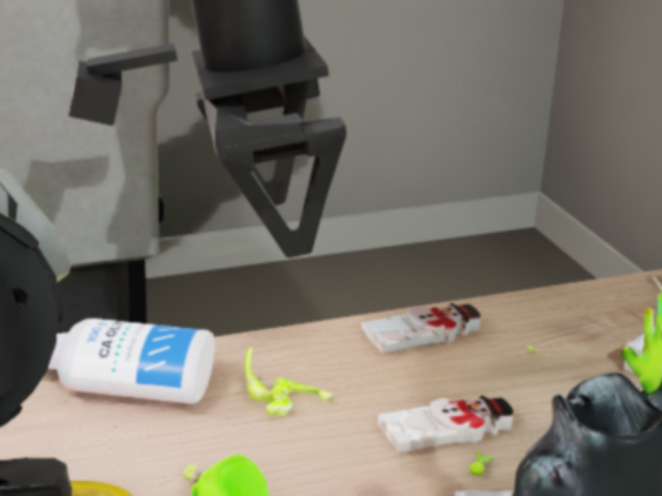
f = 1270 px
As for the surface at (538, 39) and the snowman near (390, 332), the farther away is the surface at (538, 39).
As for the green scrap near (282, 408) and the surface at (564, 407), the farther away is the green scrap near (282, 408).
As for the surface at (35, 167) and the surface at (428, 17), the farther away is the surface at (428, 17).
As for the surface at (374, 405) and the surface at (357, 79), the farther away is the surface at (357, 79).
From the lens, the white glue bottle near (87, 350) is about 769 millimetres away.
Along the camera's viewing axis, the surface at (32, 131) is 863 millimetres out.
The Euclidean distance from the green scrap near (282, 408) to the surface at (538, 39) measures 1987 millimetres.
